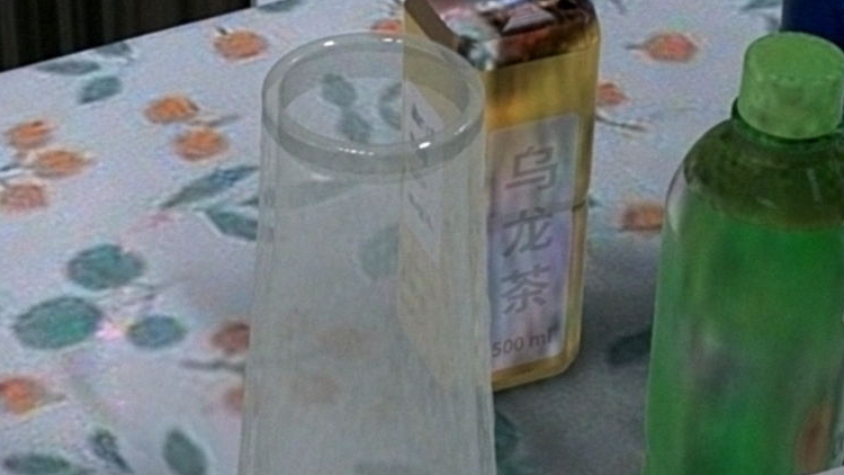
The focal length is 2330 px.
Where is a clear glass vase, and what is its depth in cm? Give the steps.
Position in the image: (341, 457)
Edge pixels: (249, 342), (489, 334)
Span in the image = sqrt((489 - 249)^2 + (342 - 334)^2) = 240 px
Actual span: about 7.2 cm
Depth = focal length * actual span / span in the image = 2330 * 7.2 / 240 = 69.9 cm
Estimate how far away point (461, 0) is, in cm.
77.9
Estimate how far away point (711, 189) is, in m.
0.663
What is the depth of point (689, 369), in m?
0.689
